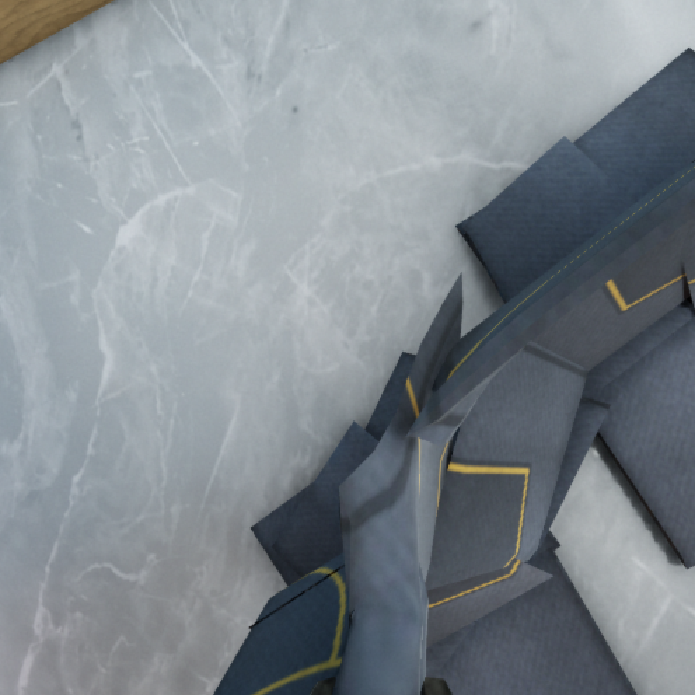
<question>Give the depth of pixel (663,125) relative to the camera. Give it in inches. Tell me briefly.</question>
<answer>That's 9.1 inches.</answer>
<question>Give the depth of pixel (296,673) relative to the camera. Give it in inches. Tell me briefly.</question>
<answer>That's 6.0 inches.</answer>
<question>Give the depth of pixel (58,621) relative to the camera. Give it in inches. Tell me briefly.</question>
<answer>That's 12.8 inches.</answer>
